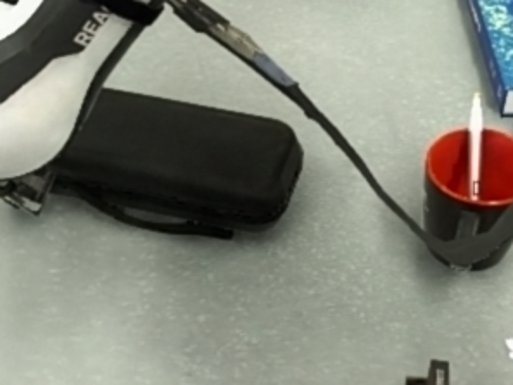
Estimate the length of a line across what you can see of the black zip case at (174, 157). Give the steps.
Real size ≈ 11.8 cm
Edge pixels: (160, 232), (185, 102)
Size in pixels = √((185 - 160)² + (232 - 102)²) = 132 px
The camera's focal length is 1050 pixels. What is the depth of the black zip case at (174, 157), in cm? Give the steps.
Distance from the camera = focal length · real size / size in pixels = 1050 · 11.8 / 132 = 93.9 cm
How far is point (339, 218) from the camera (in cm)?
89.8
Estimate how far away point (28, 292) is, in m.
0.837
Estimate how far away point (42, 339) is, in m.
0.807
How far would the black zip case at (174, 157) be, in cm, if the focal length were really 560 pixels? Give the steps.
Distance from the camera = focal length · real size / size in pixels = 560 · 11.8 / 132 = 50.1 cm
